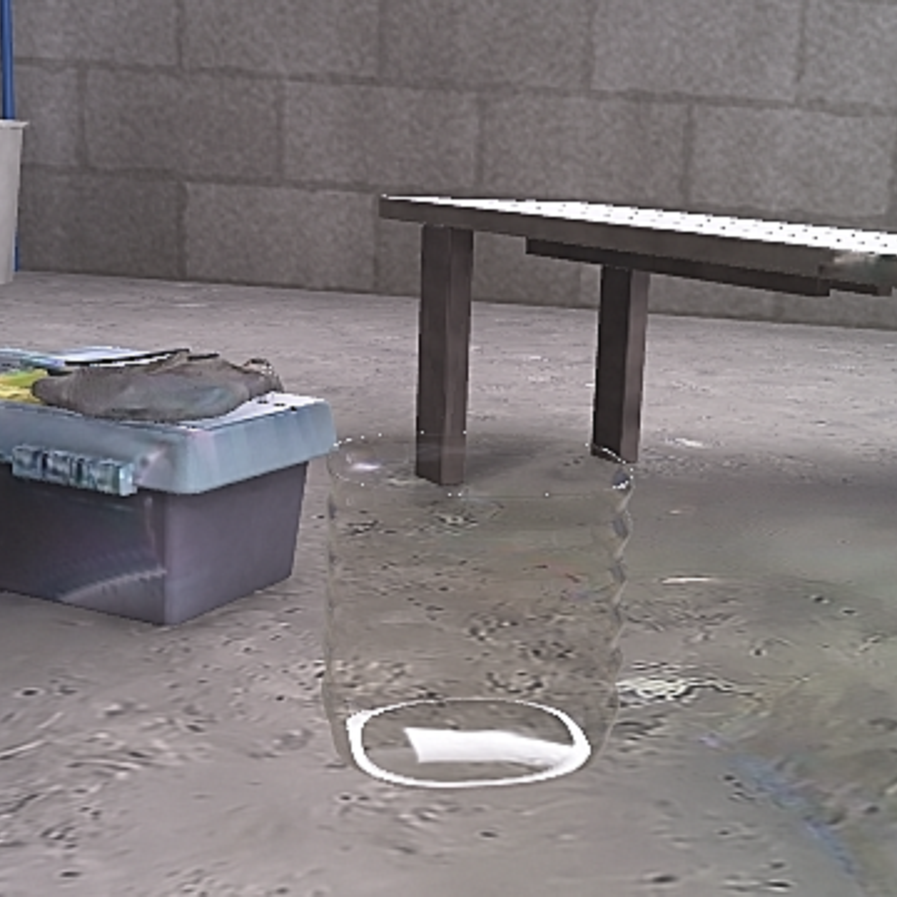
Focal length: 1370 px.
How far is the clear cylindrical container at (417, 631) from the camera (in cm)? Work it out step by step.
True size ≈ 14.3 cm
Edge pixels: (324, 610), (625, 615)
Size in pixels = √((625 − 324)² + (615 − 610)²) = 301 px
Depth = focal length × true size / size in pixels = 1370 × 14.3 / 301 = 65.1 cm
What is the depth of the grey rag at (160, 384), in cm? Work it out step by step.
True size ≈ 15.6 cm
Edge pixels: (32, 384), (280, 384)
Size in pixels = 280 − 32 = 248 px
Depth = focal length × true size / size in pixels = 1370 × 15.6 / 248 = 86.2 cm
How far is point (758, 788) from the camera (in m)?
0.673
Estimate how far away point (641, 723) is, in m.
0.742
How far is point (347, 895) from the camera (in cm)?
55.4
